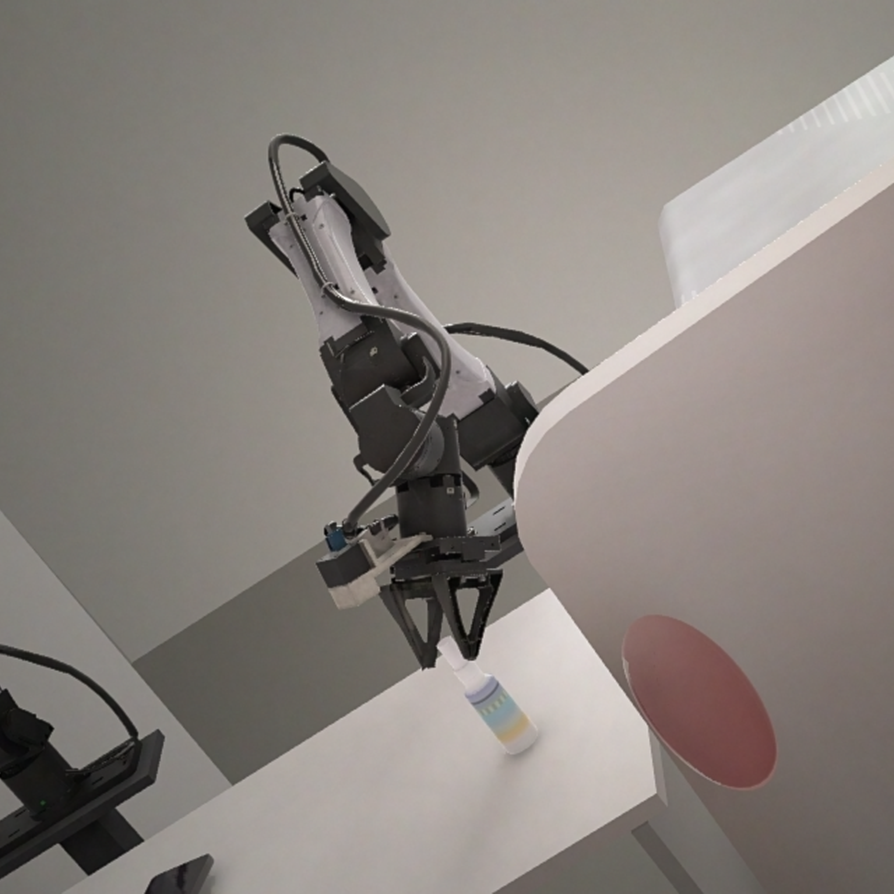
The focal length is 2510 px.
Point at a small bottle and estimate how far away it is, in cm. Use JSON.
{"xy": [504, 717], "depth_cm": 213.0}
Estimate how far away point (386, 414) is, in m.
2.033
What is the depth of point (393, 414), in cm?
203.2
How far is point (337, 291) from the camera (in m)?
2.172
